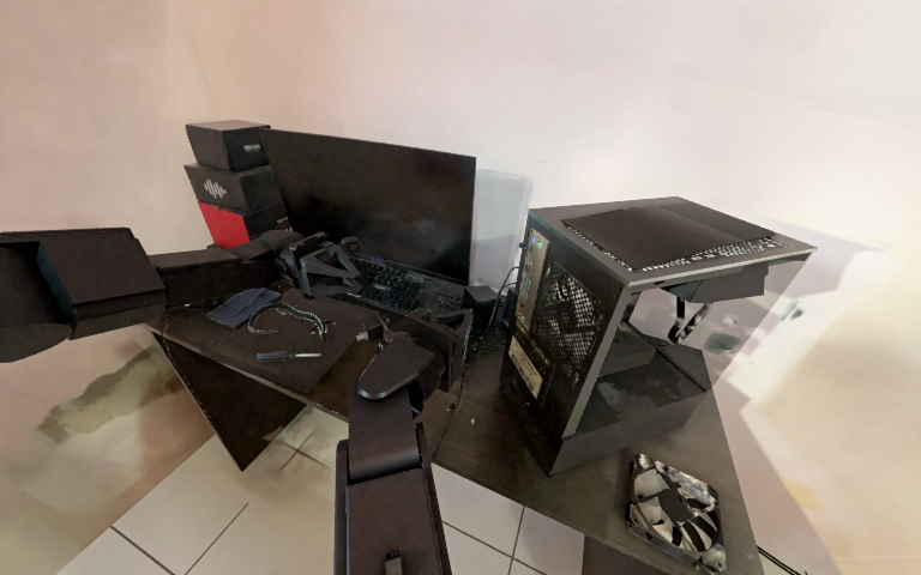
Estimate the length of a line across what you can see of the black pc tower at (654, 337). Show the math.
Actual size ≈ 41.3 cm
Edges: (639, 441), (676, 196)
Size in pixels = √((676 - 639)² + (441 - 196)²) = 248 px
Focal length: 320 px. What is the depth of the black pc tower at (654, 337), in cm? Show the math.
Depth = focal length · actual size / size in pixels = 320 · 41.3 / 248 = 53.3 cm
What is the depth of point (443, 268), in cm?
82.4
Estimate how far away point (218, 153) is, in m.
0.807
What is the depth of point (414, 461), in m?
0.276
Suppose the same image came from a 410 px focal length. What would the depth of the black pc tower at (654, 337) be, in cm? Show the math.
Depth = focal length · actual size / size in pixels = 410 · 41.3 / 248 = 68.3 cm
